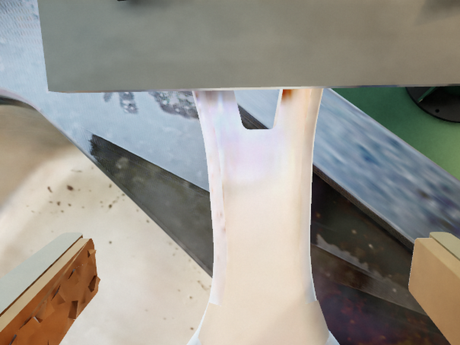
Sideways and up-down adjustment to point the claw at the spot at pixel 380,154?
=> 6.5 cm right; 0.1 cm up
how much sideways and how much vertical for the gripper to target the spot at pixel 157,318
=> 9.1 cm left; 20.0 cm down
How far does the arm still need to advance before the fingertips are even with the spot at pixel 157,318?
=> About 25.0 cm
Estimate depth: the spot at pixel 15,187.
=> About 38.2 cm
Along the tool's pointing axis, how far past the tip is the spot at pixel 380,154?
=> About 10.7 cm
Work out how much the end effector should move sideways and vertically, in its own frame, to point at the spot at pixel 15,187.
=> 24.4 cm left; 7.4 cm down
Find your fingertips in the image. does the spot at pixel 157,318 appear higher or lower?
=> Lower
